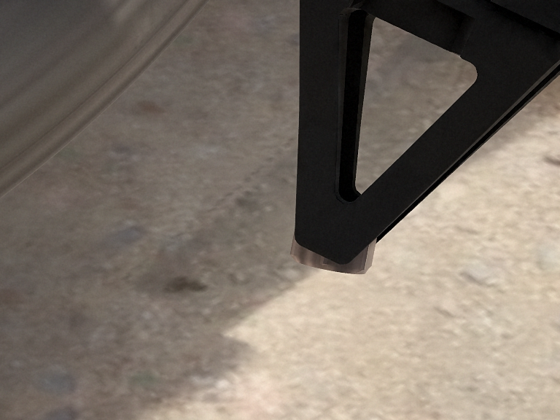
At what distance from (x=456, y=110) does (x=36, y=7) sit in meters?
0.20

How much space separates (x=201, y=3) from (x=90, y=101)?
0.06 m

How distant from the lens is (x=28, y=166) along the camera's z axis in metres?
0.74

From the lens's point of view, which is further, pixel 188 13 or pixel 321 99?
pixel 188 13

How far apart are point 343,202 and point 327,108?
0.078 ft

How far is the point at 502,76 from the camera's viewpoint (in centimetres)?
53.1

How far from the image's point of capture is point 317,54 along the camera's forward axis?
54.5 centimetres

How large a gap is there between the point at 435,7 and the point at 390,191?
46mm

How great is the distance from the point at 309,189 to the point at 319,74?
1.15 inches

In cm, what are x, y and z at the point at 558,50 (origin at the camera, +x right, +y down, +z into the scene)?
(6.5, -3.7, 52.7)

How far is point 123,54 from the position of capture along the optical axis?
28.96 inches

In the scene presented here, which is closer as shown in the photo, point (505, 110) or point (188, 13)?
point (505, 110)

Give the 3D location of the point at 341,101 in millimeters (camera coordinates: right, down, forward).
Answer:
(15, -26, 554)

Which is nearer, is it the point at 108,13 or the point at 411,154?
the point at 411,154

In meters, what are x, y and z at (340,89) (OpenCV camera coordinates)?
(0.015, -0.029, 0.551)

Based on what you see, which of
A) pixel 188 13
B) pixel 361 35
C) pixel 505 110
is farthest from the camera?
pixel 188 13

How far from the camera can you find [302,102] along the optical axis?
55.1 centimetres

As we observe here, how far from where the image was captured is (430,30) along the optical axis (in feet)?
1.77

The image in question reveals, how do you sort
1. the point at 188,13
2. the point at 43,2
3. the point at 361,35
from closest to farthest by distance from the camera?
the point at 361,35
the point at 43,2
the point at 188,13

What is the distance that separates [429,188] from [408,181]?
0.03 m

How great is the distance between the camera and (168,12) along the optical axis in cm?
74.3

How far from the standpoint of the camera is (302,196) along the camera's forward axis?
0.56 metres

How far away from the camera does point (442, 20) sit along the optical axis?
1.766ft
